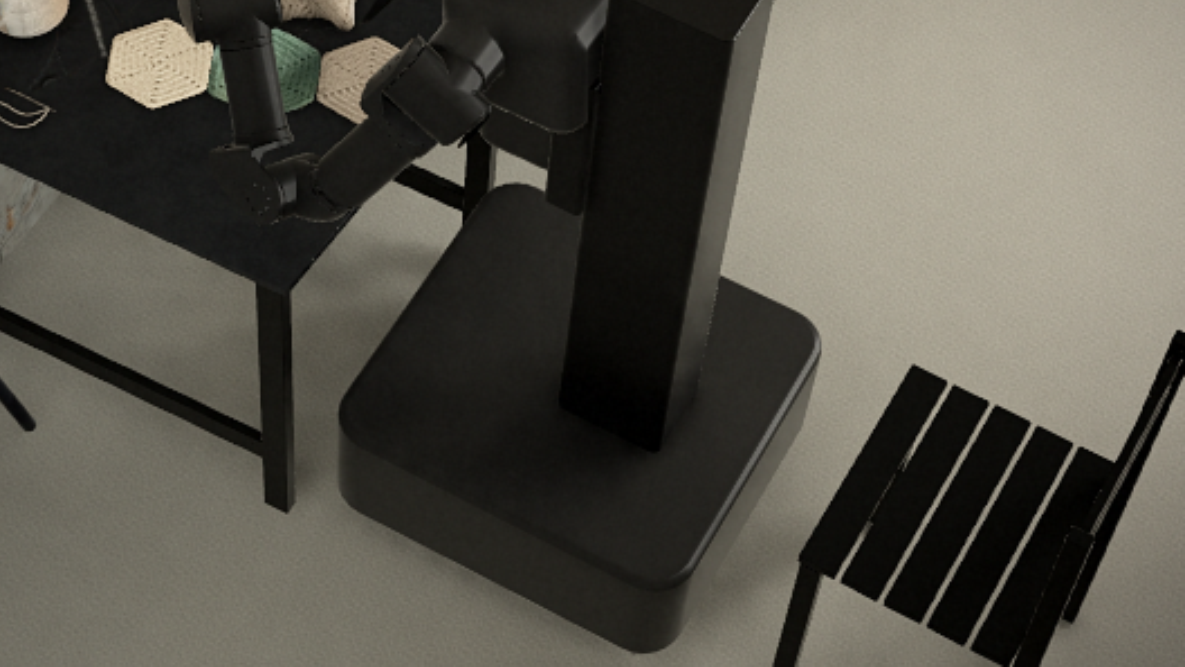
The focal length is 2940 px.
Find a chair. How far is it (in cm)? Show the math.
Position in the image: (894, 517)
Opposite edges: (828, 504), (906, 548)
Apparent size = sqrt((906 - 828)^2 + (548 - 504)^2) = 90 px
Actual size: about 13.2 cm
Distance = focal length * actual size / apparent size = 2940 * 13.2 / 90 = 431.2 cm
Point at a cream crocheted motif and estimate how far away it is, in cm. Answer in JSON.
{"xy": [162, 55], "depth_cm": 442.0}
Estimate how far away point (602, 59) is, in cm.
389.0
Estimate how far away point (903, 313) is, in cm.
510.5
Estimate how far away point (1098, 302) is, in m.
5.133
